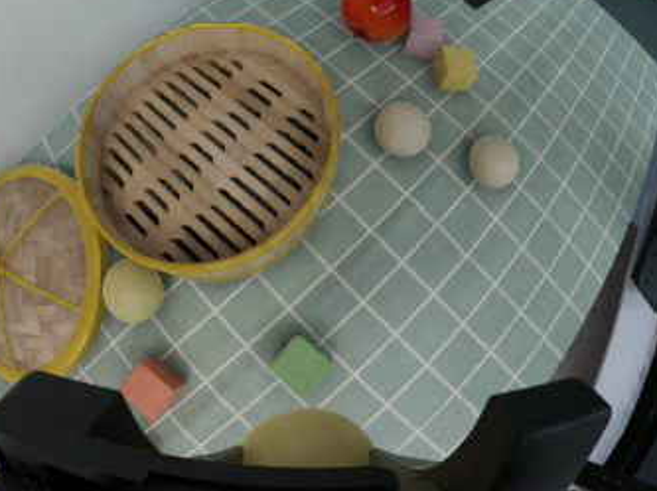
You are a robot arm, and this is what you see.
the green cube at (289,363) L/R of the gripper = left
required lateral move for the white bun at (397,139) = right
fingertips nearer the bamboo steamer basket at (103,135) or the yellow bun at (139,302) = yellow bun
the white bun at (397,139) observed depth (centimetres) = 30
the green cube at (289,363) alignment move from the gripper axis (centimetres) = 1 to the left / 3 down
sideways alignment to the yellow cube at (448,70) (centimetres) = 14 to the right
